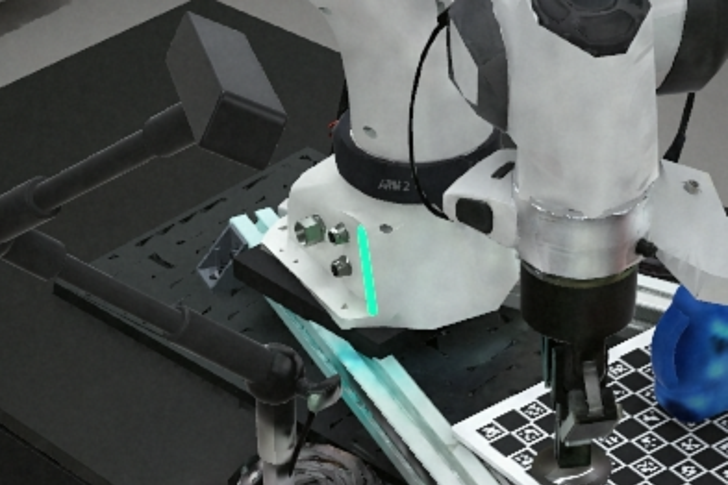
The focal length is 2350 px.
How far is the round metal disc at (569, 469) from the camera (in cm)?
157.7
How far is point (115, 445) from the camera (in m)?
1.85
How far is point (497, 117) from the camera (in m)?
1.45
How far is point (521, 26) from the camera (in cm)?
139.2
